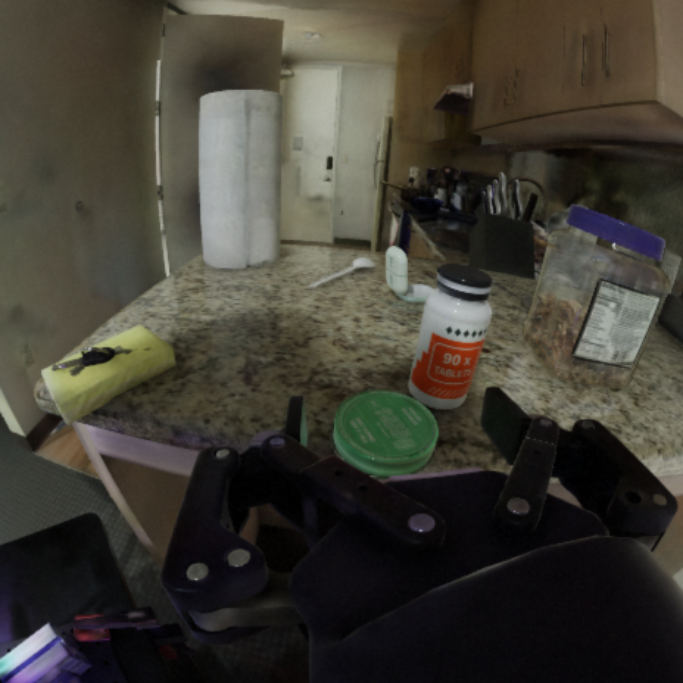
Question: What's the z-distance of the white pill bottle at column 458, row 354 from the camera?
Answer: about 23.9 cm

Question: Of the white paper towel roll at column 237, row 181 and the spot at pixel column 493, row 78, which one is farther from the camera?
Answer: the spot at pixel column 493, row 78

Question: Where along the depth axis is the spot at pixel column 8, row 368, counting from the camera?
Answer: about 102.9 cm

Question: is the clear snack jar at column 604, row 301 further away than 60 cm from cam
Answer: no

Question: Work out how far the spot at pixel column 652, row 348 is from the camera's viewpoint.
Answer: about 42.8 cm

